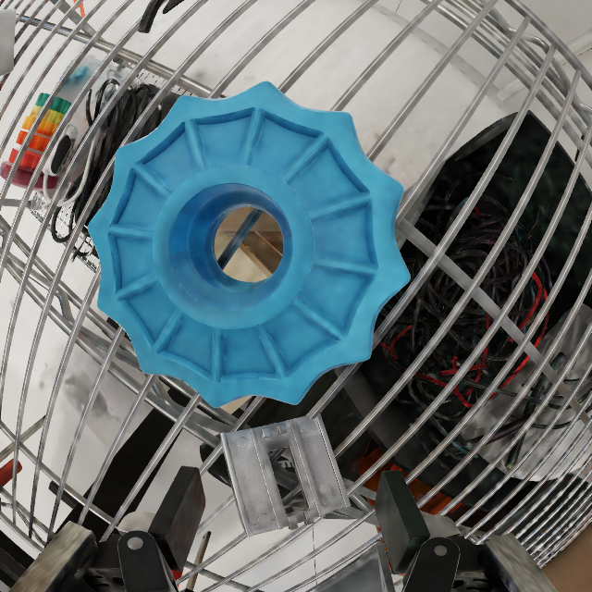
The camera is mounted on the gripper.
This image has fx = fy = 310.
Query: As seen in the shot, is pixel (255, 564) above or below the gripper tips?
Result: In the shot, pixel (255, 564) is below the gripper tips.
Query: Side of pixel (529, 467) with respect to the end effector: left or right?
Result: The answer is right.
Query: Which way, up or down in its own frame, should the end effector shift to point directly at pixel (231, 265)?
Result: Go up.
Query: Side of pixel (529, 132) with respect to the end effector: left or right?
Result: The answer is right.
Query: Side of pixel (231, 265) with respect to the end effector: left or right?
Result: The answer is left.
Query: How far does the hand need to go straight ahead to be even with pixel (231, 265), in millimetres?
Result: Around 212 millimetres to go.
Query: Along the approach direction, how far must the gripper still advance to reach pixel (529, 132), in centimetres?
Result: Pixel (529, 132): 12.0 centimetres.
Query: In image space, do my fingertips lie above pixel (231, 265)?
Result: No.
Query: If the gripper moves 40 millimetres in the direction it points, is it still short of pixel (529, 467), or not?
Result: Yes
